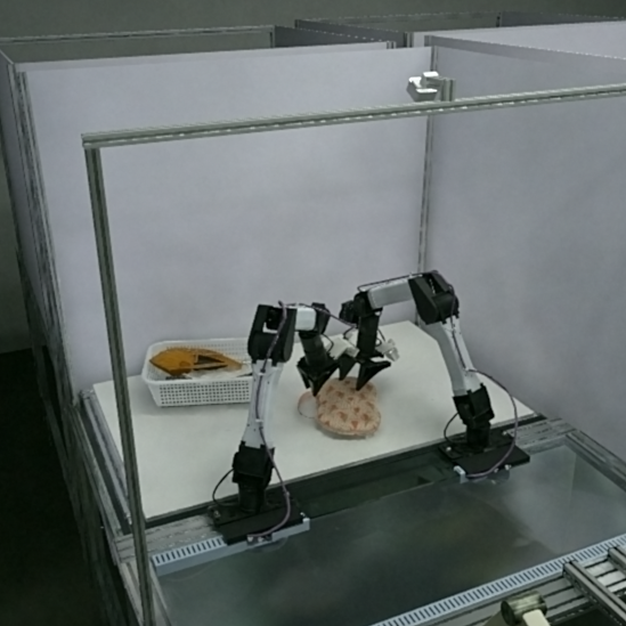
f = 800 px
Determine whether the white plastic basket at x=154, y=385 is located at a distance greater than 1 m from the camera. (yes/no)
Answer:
yes
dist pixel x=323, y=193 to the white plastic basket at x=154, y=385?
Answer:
approximately 0.80 m
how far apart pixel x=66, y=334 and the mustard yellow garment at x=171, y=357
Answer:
approximately 0.31 m
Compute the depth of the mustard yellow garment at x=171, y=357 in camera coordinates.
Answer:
approximately 2.31 m
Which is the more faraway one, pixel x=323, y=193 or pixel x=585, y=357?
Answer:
pixel x=323, y=193
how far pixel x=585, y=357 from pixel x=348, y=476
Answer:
approximately 0.69 m
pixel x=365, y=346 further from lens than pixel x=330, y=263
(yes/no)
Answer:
no
